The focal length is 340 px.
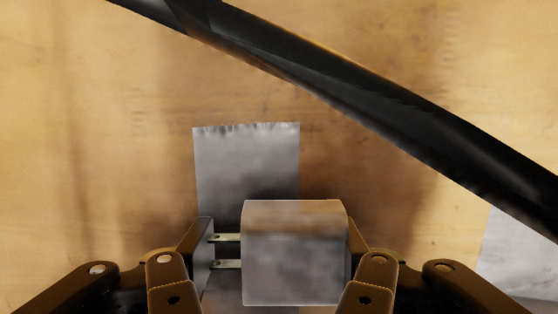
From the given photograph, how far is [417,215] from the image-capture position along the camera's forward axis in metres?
0.16

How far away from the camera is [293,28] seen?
13.9cm

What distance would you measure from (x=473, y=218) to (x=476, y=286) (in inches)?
2.99

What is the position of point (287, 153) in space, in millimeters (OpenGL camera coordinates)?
(4, 1, -153)

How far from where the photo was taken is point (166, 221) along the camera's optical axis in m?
0.16

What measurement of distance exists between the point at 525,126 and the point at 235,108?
0.13 metres

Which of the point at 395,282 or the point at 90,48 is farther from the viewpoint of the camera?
the point at 90,48

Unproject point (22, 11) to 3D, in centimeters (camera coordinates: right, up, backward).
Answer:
(-10.3, 5.8, -13.7)

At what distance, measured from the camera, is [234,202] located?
159 millimetres

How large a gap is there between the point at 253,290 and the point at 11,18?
0.15 m

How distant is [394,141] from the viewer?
3.3 centimetres

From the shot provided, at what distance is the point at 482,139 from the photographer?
28mm

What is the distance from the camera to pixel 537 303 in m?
0.17

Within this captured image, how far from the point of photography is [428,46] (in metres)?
0.14

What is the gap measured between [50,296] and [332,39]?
0.13m

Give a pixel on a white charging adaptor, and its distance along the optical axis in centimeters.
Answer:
(280,250), 13.1 centimeters

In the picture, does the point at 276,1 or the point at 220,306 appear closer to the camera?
the point at 276,1

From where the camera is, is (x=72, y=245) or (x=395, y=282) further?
(x=72, y=245)
